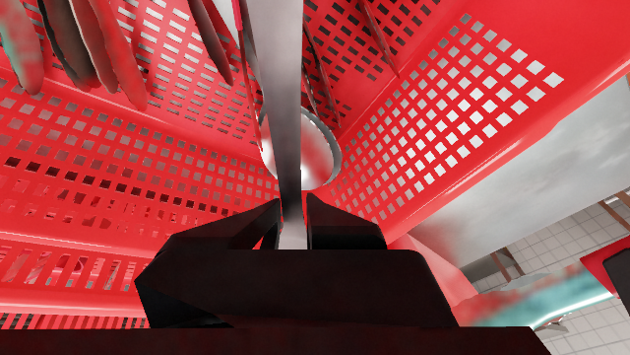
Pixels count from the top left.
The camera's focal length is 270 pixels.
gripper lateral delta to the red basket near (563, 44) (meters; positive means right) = 0.171
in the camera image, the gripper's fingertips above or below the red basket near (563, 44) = below
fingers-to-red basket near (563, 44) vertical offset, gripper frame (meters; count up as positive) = 0.082
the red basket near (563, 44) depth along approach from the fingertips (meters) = 0.063
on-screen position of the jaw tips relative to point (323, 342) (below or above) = above
